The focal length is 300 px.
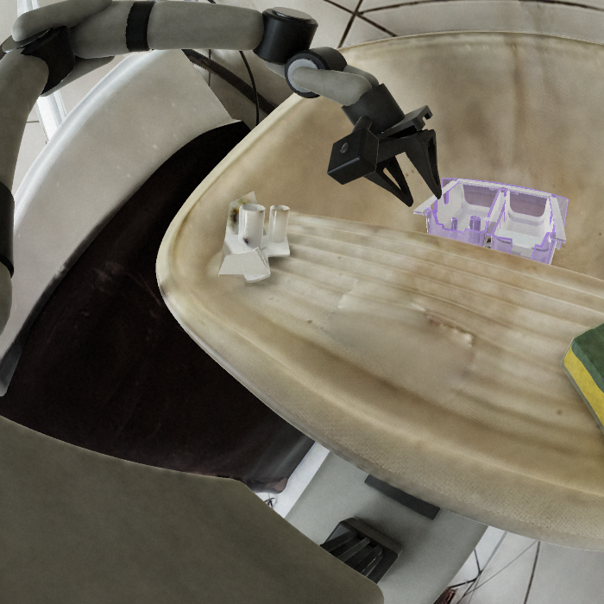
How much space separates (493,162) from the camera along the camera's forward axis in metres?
0.383

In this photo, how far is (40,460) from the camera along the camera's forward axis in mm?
79

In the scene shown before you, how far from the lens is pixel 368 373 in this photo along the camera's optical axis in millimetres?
163

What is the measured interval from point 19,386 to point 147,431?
0.241m

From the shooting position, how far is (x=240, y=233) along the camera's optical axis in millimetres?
285

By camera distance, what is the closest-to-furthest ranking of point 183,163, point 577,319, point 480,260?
point 577,319 → point 480,260 → point 183,163

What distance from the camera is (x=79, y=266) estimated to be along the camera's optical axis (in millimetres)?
311

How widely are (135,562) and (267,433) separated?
0.683 metres

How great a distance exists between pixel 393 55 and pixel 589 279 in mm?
419

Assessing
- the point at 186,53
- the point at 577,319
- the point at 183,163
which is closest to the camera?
the point at 577,319

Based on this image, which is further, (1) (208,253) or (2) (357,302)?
(1) (208,253)

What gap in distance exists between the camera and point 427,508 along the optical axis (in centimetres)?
53.0

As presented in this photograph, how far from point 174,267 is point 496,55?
0.495 m

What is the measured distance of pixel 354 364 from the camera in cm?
17.0

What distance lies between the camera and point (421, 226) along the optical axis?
517 mm

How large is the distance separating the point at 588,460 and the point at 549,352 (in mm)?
75

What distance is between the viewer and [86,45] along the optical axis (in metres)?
0.168

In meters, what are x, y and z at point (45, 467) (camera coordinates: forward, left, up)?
(0.078, 0.107, -0.068)

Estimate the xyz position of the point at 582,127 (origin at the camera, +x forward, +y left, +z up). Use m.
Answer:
(0.231, -0.388, 0.244)

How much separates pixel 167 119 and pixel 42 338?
33.8 centimetres

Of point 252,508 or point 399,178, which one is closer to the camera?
point 252,508

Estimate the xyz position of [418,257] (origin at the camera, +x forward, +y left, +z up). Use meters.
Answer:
(0.248, -0.103, 0.039)
